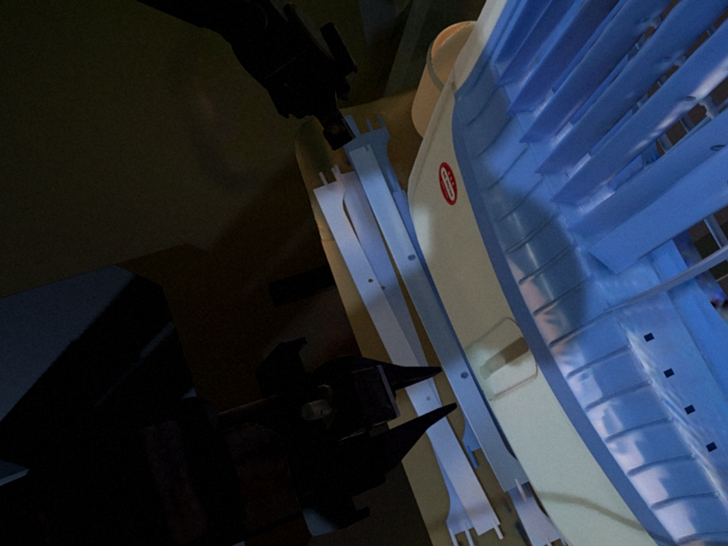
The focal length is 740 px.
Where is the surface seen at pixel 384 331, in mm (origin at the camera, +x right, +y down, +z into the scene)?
(25, 71, 897)

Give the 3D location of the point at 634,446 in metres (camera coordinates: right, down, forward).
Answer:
(0.216, 0.138, 0.589)

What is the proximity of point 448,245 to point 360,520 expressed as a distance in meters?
0.477

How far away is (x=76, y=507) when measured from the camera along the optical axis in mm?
347

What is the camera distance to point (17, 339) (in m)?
1.177

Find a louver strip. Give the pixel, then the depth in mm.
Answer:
[467, 398], 877 mm

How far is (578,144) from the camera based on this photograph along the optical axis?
0.543 metres

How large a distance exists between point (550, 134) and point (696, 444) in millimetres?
259

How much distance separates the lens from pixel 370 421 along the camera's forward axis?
316 millimetres

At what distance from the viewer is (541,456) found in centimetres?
77.2

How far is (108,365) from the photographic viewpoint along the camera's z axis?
1185mm

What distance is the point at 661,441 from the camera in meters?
0.559

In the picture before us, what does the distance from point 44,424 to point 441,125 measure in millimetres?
794

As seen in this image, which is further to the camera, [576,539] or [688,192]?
[576,539]

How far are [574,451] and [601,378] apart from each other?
0.131 m

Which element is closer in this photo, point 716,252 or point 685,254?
point 716,252

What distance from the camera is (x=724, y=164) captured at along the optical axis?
41.3cm

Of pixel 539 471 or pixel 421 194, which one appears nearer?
pixel 539 471
